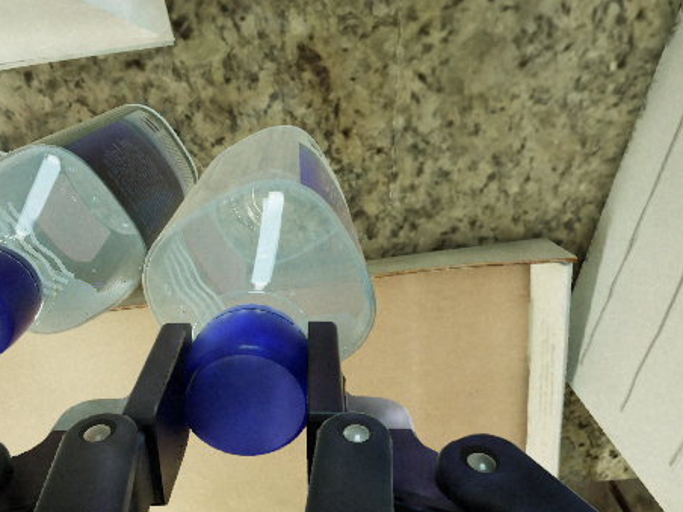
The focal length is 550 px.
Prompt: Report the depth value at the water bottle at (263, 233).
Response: Approx. 0.145m.

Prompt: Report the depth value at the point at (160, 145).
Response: Approx. 0.260m.

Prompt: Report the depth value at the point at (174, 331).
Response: Approx. 0.121m.

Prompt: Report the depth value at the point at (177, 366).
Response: Approx. 0.111m.

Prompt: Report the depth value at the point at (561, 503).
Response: Approx. 0.077m.

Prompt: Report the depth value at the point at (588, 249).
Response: Approx. 0.345m.

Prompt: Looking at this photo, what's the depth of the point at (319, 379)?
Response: Approx. 0.106m.

